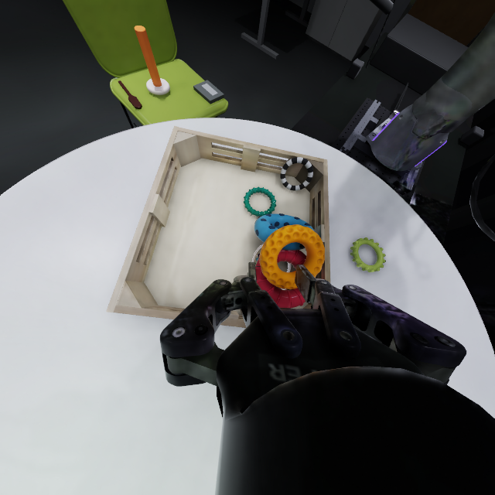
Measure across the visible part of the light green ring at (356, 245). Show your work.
Real span ≈ 6.9 cm
Edges: (350, 254), (385, 254)
Apparent span = 385 - 350 = 35 px
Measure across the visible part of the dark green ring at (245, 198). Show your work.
Real span ≈ 6.2 cm
Edges: (243, 201), (276, 201)
Apparent span = 276 - 243 = 33 px
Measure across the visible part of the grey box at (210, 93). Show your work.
Real span ≈ 13.4 cm
Edges: (199, 83), (218, 100)
Apparent span = √((218 - 199)² + (100 - 83)²) = 25 px
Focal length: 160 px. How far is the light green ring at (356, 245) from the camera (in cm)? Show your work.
Distance from the camera = focal length · real span / apparent span = 160 · 6.9 / 35 = 31.5 cm
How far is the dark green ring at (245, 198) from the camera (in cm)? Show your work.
Distance from the camera = focal length · real span / apparent span = 160 · 6.2 / 33 = 30.1 cm
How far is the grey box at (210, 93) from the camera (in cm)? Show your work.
Distance from the camera = focal length · real span / apparent span = 160 · 13.4 / 25 = 85.8 cm
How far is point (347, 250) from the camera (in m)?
0.311
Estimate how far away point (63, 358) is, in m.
0.209
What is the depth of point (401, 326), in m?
0.082
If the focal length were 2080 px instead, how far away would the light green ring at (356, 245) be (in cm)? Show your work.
Distance from the camera = focal length · real span / apparent span = 2080 · 6.9 / 35 = 410.1 cm
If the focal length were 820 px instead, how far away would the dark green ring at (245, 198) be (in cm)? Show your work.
Distance from the camera = focal length · real span / apparent span = 820 · 6.2 / 33 = 154.1 cm
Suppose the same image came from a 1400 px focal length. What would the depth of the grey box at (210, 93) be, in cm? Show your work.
Distance from the camera = focal length · real span / apparent span = 1400 · 13.4 / 25 = 750.4 cm
